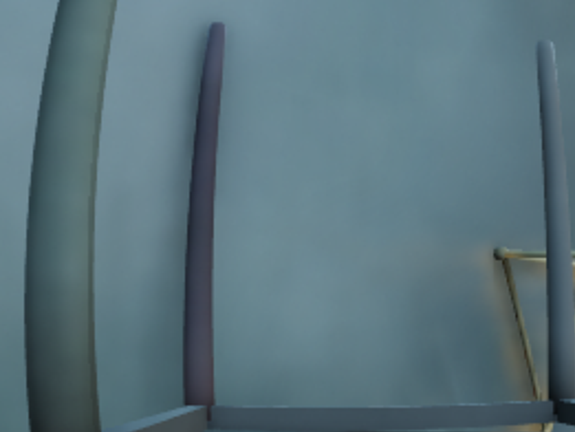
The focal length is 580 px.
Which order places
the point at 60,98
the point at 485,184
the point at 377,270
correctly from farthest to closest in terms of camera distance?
the point at 485,184
the point at 377,270
the point at 60,98

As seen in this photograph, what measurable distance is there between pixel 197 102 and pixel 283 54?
13.5 centimetres

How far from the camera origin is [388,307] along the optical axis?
753 mm

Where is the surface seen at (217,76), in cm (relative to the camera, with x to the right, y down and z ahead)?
(-7.2, -13.7, 56.0)

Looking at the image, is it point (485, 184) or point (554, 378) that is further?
point (485, 184)

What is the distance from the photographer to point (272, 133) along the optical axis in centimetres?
64.1

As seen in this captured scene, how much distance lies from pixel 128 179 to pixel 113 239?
5.6cm

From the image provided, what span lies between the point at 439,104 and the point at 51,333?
0.768 meters

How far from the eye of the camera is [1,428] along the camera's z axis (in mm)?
426

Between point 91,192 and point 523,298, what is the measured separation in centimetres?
96.6

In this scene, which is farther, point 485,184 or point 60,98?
point 485,184

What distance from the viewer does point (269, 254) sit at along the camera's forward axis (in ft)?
2.067

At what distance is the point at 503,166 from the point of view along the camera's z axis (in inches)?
38.59

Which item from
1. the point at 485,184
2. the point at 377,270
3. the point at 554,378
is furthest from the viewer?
the point at 485,184

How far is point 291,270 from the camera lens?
0.649 m

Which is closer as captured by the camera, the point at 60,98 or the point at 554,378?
the point at 60,98

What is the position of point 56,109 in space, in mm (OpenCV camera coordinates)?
(-84, -39, 197)

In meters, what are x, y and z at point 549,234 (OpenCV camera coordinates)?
(0.242, 0.015, 0.497)

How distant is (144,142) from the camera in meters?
0.539

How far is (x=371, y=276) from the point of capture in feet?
2.409

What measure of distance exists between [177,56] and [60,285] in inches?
16.47

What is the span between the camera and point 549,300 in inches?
19.00
